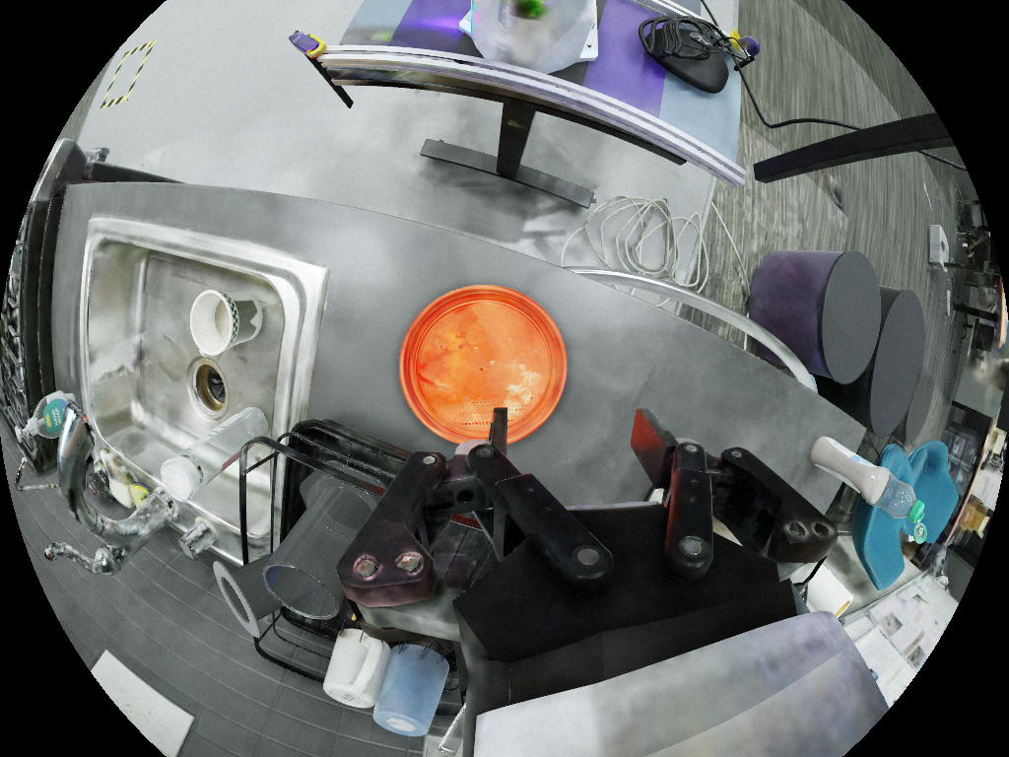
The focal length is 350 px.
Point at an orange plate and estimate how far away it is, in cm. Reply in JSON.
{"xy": [462, 354], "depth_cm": 32.6}
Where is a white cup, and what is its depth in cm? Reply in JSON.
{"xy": [235, 326], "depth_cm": 35.1}
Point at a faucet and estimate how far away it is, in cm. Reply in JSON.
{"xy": [141, 527], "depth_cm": 27.9}
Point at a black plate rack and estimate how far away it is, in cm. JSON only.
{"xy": [340, 476], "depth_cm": 22.3}
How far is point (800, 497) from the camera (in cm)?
8.1
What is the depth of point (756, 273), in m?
1.160
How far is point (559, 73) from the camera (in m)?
0.321
